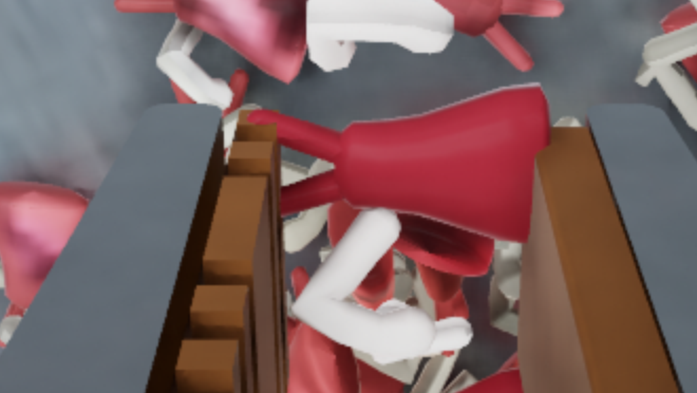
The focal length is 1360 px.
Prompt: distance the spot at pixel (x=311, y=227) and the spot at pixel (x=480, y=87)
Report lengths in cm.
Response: 1.7 cm

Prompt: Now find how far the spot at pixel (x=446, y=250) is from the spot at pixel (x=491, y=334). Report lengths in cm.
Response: 2.2 cm

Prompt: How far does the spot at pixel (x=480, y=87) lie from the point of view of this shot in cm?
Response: 10.8 cm

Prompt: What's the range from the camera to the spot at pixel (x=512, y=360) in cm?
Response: 11.3 cm

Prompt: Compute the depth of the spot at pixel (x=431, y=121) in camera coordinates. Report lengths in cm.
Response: 6.8 cm

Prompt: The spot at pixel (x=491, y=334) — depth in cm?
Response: 11.6 cm

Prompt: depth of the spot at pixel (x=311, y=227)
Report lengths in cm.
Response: 10.8 cm

